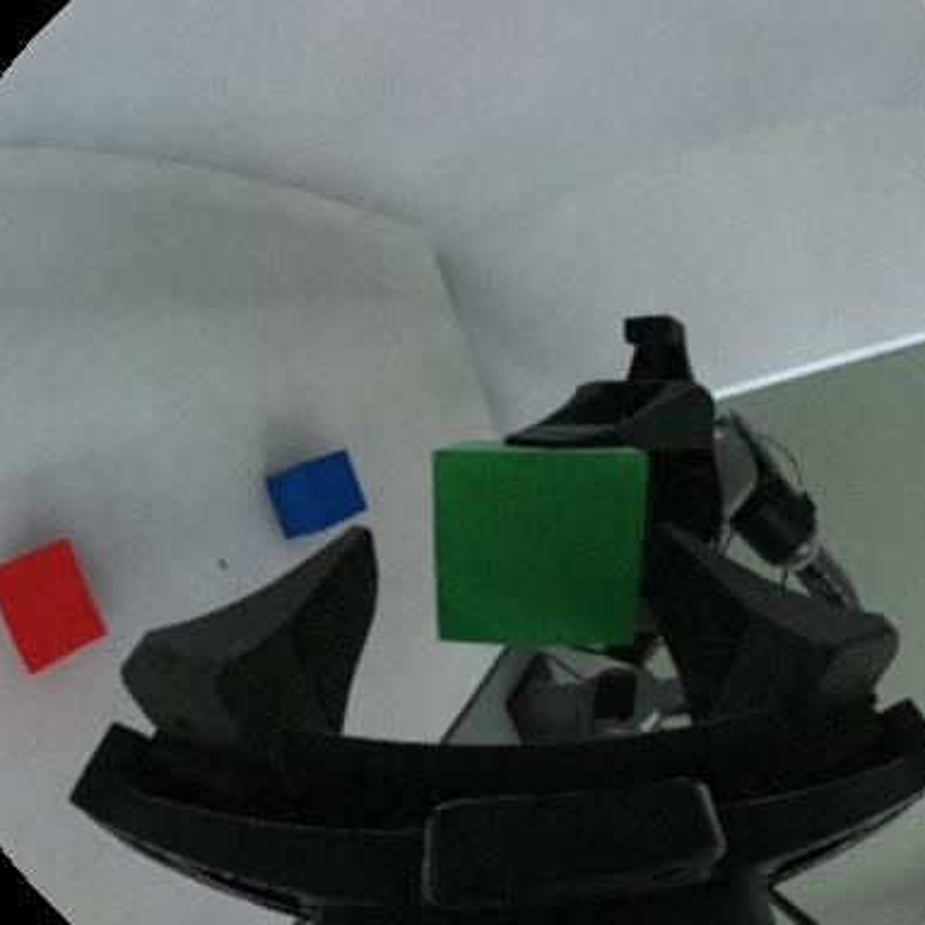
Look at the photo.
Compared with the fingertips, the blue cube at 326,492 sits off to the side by 12.1 cm left.
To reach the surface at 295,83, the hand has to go left.
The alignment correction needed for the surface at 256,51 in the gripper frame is 17.5 cm left and 27.4 cm up.
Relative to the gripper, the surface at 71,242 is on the left.
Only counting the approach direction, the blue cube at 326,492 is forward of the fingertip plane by 16.1 cm.
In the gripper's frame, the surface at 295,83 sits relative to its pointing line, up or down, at 26.4 cm up.
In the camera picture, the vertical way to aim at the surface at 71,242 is up.
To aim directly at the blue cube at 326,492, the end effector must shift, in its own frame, down.
